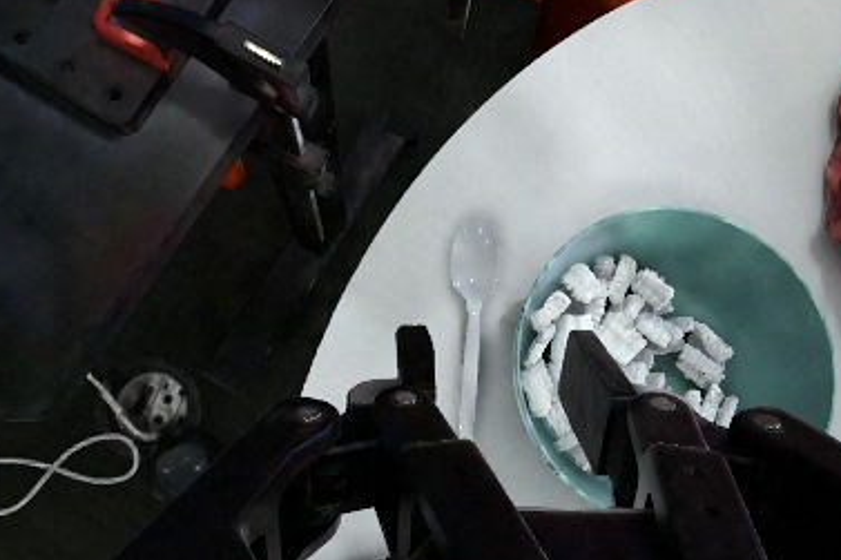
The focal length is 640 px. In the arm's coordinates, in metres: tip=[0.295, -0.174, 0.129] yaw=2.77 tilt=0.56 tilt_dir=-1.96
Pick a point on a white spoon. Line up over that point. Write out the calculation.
White spoon: at (480, 253)
Going straight down, the gripper lands at: (423, 390)
Error right in the image ≈ 0.034 m
Error up in the image ≈ 0.085 m
Image right, in the arm's axes = (cos(yaw), sin(yaw)) = (cos(2.77), sin(2.77)) = (-0.932, 0.363)
Image up, in the arm's axes = (-sin(yaw), cos(yaw)) = (-0.363, -0.932)
Move = error right * image right + error up * image up = 0.034 * (-0.932, 0.363) + 0.085 * (-0.363, -0.932) = (-0.063, -0.067) m
Target = tip + move = (0.295, -0.174) + (-0.063, -0.067) = (0.232, -0.241) m
Length of the move = sqrt((-0.063)^2 + (-0.067)^2) = 0.092 m
Lined up already (within 0.02 m)? 0.092 >= 0.02, so no
